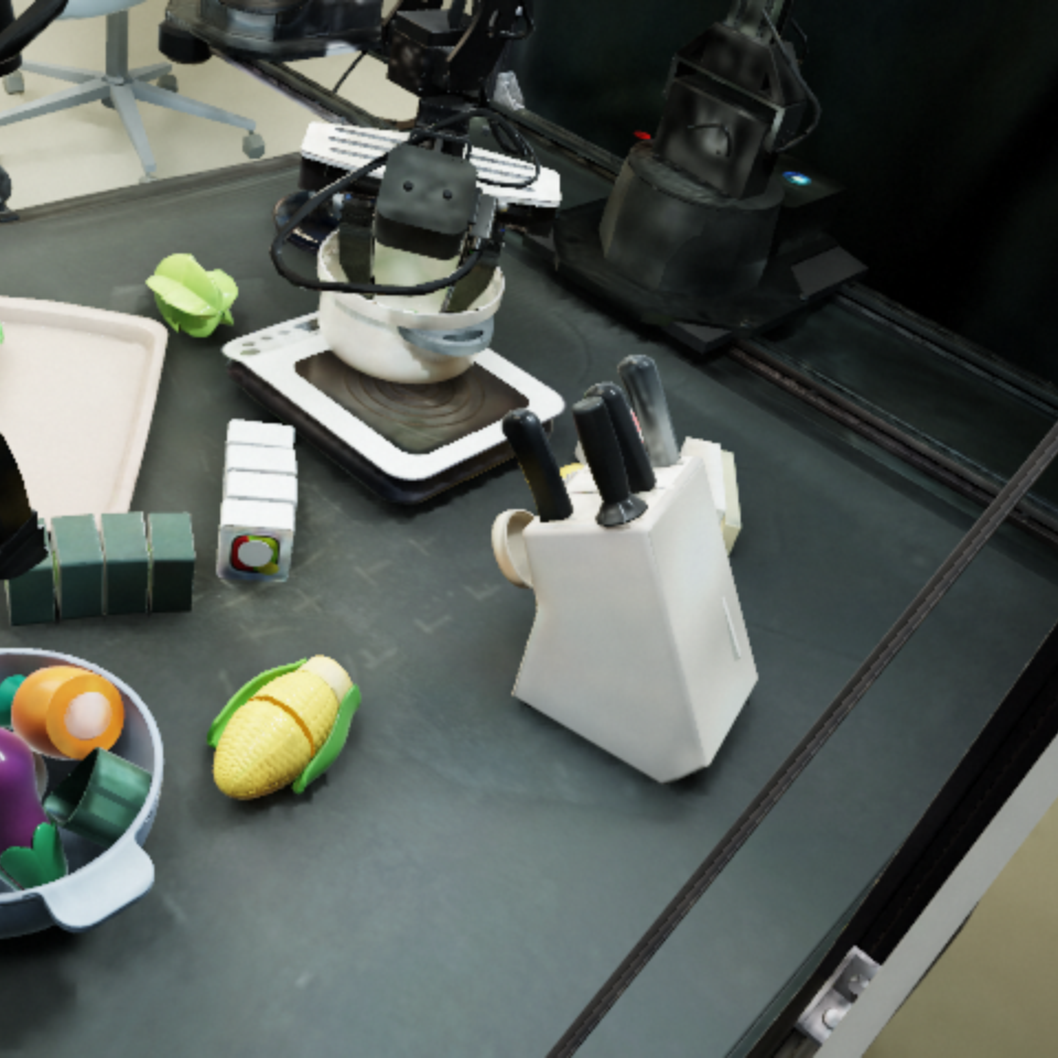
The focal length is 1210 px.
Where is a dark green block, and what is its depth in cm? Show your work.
Location: (78, 549)
Edges: (74, 516), (81, 616)
Apparent span = √((81 − 74)² + (616 − 516)²) = 100 px
Physical span ≈ 4.9 cm
Depth = focal length × physical span / apparent span = 1210 × 4.9 / 100 = 59.3 cm
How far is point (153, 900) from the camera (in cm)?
48.9
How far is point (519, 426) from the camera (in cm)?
53.0
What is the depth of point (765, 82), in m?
0.865
